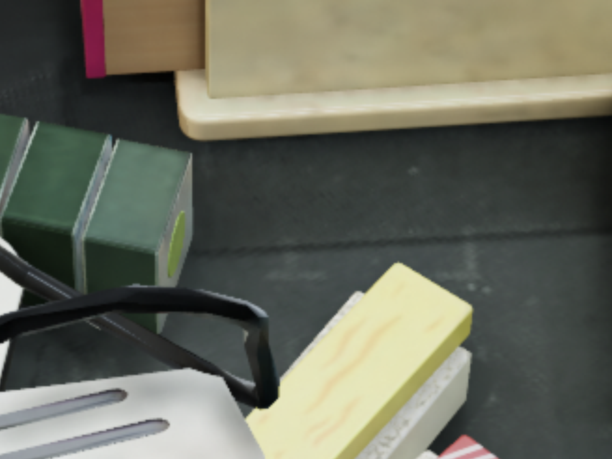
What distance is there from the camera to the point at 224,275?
0.79 m

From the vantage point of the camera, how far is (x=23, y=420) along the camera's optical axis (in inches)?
20.94

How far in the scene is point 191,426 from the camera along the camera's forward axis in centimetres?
51.8

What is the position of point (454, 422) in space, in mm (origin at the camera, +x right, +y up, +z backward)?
(39, -51, -757)

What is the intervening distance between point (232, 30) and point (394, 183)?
6.5 centimetres

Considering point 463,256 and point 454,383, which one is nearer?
point 454,383

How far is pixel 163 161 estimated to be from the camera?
2.506 feet

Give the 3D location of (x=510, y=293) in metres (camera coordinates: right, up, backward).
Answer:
(0.056, -0.018, -0.785)

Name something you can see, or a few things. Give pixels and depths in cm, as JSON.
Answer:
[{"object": "yellow block", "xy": [325, 389], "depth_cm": 72.1}, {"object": "green block", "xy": [124, 249], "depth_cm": 74.6}]

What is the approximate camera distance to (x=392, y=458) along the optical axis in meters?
0.73

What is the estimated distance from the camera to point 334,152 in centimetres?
81.6

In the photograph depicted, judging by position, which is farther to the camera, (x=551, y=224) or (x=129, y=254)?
(x=551, y=224)

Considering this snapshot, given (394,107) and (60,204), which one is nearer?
(60,204)

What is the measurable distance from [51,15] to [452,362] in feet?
0.60

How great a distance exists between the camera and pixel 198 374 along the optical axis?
21.08 inches

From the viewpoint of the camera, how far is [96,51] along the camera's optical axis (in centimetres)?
80.7
